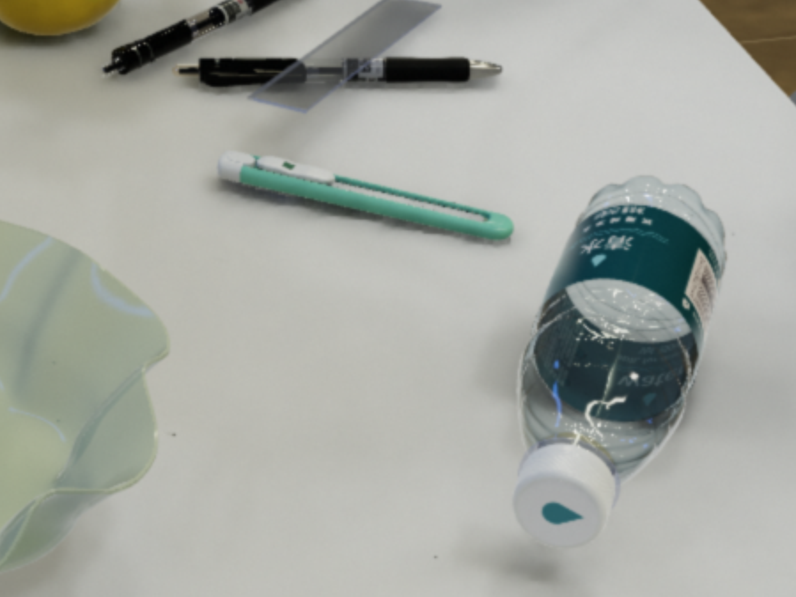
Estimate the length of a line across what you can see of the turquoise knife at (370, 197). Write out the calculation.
Physical size ≈ 12.6 cm
Edge pixels: (218, 161), (514, 231)
Size in pixels = √((514 - 218)² + (231 - 161)²) = 304 px
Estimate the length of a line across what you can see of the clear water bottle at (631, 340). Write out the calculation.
Physical size ≈ 5.9 cm
Edge pixels: (539, 309), (699, 363)
Size in pixels = √((699 - 539)² + (363 - 309)²) = 169 px
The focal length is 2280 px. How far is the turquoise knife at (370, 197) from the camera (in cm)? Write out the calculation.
Depth = focal length · physical size / size in pixels = 2280 · 12.6 / 304 = 94.5 cm
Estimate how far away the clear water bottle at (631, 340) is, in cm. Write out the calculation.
Depth = focal length · physical size / size in pixels = 2280 · 5.9 / 169 = 79.6 cm
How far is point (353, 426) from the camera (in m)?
0.811
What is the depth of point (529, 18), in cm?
109.4
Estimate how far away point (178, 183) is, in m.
0.952
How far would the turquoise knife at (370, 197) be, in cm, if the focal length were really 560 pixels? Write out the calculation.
Depth = focal length · physical size / size in pixels = 560 · 12.6 / 304 = 23.2 cm
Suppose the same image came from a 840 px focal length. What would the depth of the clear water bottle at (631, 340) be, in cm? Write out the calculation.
Depth = focal length · physical size / size in pixels = 840 · 5.9 / 169 = 29.3 cm
